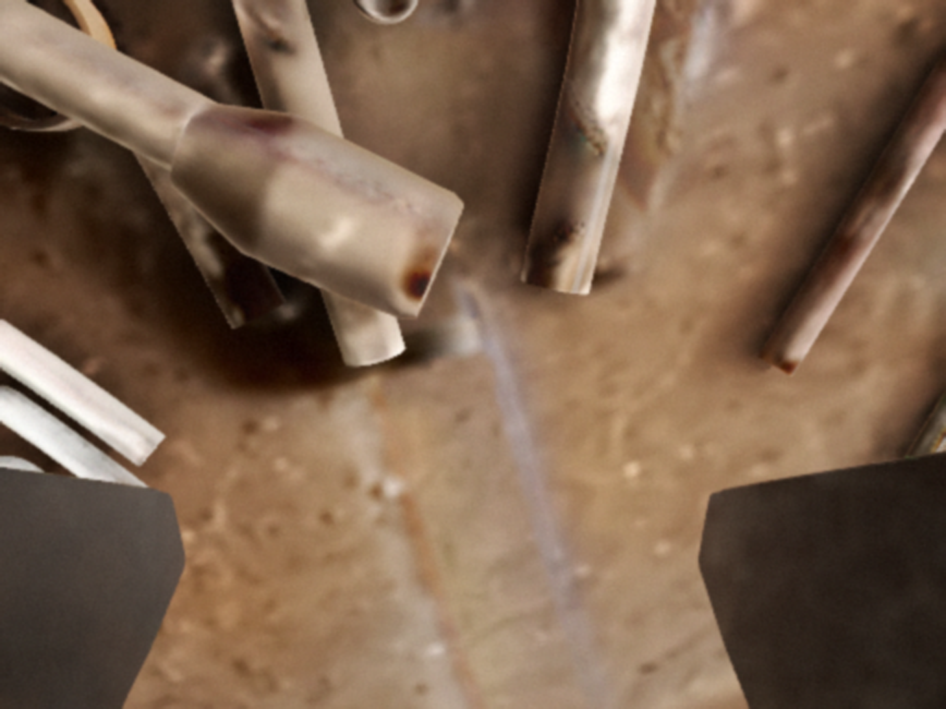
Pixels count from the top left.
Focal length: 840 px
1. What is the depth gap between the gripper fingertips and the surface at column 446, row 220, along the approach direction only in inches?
1.4 in
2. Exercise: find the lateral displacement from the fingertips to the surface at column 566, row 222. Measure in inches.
0.8 in to the right
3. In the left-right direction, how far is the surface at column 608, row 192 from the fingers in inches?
1.1 in to the right
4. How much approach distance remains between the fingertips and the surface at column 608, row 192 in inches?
2.4 in
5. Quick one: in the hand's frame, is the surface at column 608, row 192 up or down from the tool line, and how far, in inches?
0.9 in up
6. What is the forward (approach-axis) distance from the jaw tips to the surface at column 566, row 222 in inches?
2.2 in
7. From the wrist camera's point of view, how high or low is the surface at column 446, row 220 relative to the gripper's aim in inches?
1.0 in up
